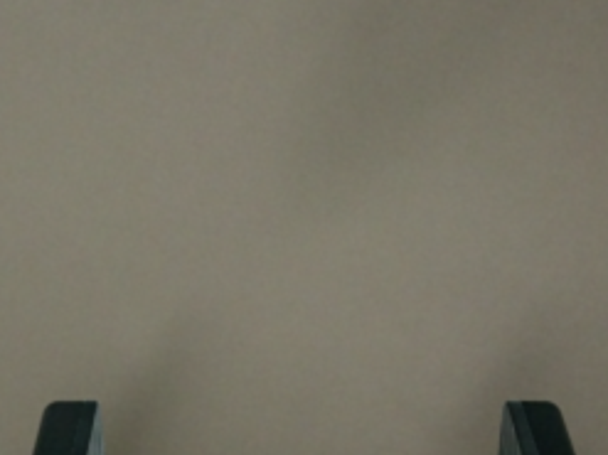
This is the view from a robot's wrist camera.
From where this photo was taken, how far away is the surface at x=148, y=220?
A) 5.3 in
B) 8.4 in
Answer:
B)
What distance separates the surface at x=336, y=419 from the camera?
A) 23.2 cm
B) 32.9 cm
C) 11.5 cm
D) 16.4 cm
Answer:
A)
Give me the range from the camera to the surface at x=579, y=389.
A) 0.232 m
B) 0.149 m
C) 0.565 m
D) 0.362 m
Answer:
A)
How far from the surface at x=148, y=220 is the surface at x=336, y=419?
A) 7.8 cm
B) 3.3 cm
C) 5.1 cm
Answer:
C)
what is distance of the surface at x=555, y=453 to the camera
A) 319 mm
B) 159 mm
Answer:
B)
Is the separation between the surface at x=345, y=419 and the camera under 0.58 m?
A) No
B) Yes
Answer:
B)
